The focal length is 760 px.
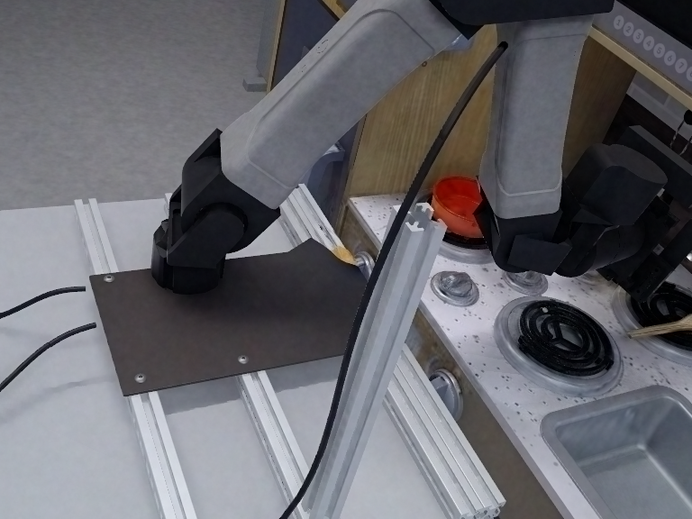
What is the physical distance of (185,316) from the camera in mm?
623

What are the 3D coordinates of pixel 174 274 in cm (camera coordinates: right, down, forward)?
(-14.1, 1.2, 62.9)

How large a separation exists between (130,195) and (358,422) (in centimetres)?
149.2

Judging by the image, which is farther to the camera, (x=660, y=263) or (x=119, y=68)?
(x=119, y=68)

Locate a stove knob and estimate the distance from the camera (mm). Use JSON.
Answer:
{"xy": [448, 280], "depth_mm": 811}

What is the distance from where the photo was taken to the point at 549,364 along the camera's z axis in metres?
0.744

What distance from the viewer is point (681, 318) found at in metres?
0.857

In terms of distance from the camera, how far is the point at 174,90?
226.0 centimetres

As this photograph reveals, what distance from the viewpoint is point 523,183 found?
623 mm

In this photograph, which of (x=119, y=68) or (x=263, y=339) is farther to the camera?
(x=119, y=68)

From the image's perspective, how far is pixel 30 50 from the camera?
2.263 m

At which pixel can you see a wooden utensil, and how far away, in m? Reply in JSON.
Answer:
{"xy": [636, 332], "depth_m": 0.802}

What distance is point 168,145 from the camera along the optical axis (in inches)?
79.85

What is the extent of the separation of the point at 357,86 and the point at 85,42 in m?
2.072

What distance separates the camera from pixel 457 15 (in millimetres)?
501

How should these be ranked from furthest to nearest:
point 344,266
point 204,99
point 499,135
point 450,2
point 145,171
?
point 204,99 > point 145,171 > point 344,266 > point 499,135 > point 450,2

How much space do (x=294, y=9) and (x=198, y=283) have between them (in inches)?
21.28

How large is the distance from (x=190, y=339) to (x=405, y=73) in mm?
264

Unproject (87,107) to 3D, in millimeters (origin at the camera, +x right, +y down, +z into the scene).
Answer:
(-705, -415, 2087)
